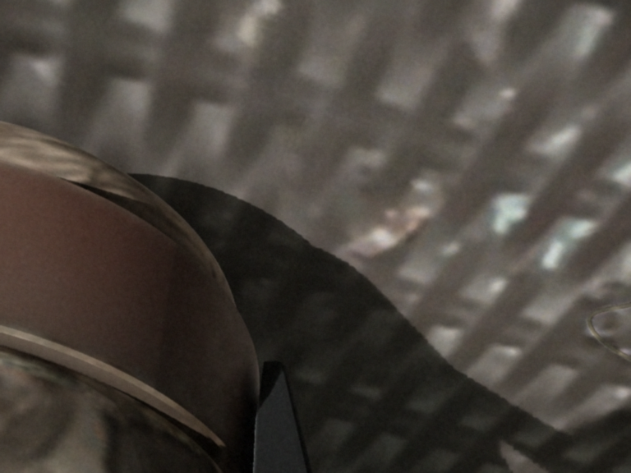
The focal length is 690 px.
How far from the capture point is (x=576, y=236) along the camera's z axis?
0.503 feet

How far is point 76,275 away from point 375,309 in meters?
0.097

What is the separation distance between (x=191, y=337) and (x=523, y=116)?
79 millimetres

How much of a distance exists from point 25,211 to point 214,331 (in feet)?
0.102

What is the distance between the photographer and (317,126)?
5.39 inches

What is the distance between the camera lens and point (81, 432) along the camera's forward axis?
7.4 centimetres

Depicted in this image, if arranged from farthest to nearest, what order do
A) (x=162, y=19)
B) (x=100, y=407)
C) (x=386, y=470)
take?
(x=386, y=470) → (x=162, y=19) → (x=100, y=407)

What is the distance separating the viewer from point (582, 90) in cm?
13.0

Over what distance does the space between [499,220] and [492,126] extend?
2.5 cm

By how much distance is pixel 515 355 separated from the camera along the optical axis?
0.178 m

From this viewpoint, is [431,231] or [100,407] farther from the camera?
[431,231]

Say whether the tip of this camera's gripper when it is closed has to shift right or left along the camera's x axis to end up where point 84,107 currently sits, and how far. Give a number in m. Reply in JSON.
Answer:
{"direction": "left", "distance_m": 0.025}

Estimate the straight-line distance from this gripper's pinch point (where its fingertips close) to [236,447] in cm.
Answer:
2.6

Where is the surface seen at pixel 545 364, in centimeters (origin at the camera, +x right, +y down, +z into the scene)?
(5.9, 3.3, 17.9)

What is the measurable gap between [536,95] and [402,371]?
0.273 ft

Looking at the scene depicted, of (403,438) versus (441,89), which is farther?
(403,438)

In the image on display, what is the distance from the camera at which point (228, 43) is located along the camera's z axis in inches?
4.87

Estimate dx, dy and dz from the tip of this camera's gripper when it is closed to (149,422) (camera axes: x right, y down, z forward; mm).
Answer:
(-1, -4, -37)

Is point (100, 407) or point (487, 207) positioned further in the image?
point (487, 207)

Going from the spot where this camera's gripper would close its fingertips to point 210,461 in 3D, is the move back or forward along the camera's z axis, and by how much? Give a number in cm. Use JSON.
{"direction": "back", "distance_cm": 2.8}

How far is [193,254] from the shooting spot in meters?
0.115

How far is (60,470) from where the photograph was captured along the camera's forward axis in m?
0.070

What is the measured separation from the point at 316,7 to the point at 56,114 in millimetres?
53

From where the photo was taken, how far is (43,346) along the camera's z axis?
0.076 m

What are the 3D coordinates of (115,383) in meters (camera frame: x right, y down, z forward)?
(-0.023, 0.017, 0.081)

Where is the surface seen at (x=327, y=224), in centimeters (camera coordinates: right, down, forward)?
(0.3, -0.3, 15.4)

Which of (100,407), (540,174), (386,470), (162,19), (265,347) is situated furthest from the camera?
(386,470)
